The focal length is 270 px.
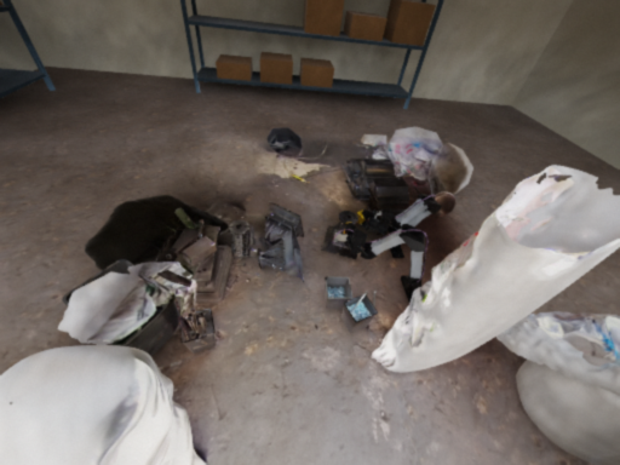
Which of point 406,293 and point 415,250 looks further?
point 406,293

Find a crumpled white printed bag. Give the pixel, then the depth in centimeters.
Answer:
[407, 142], 207.2 centimeters

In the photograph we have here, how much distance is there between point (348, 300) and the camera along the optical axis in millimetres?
1299

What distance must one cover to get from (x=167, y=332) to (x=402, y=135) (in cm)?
205.1

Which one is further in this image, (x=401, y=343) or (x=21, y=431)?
(x=401, y=343)

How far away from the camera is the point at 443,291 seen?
2.915 feet

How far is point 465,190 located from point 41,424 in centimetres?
275.0

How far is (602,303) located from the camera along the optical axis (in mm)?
1616

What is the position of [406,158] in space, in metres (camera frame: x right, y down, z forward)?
(0.752, -0.582, 2.106)

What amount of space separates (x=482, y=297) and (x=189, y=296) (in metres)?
1.127

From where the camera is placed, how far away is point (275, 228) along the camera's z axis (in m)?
1.641

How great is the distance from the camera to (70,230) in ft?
5.240

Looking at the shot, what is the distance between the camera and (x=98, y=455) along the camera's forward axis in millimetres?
522

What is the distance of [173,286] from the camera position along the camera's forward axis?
1.234 metres

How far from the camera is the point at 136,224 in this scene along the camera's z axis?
54.54 inches

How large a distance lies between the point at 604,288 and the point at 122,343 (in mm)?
2631

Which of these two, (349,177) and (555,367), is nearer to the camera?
(555,367)

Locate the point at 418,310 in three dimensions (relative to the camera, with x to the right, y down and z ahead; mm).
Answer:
(430, 310, 1070)

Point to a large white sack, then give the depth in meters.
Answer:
(481, 296), 0.726 meters
